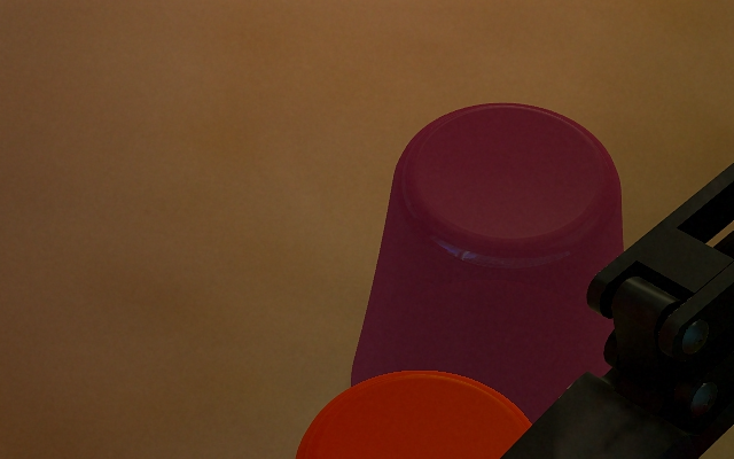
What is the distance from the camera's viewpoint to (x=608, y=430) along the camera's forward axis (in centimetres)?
26.4

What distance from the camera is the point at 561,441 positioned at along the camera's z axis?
266mm

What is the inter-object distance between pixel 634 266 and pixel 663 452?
0.02m

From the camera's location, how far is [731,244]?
273 millimetres

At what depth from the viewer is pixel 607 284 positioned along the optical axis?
262 millimetres

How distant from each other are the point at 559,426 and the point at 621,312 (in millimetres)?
18

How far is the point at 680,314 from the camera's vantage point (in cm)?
25.4

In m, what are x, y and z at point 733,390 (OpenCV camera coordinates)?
(0.045, 0.020, 0.265)

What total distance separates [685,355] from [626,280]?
0.040 feet

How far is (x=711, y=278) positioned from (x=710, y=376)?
1.3cm

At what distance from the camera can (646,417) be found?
264 millimetres

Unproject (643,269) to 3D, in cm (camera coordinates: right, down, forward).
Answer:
(3.4, 0.5, 26.3)

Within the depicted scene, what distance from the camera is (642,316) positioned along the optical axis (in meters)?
0.26

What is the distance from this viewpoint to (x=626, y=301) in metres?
0.26

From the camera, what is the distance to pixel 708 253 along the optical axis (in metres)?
0.26

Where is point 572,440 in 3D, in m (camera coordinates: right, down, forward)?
(0.026, 0.026, 0.265)
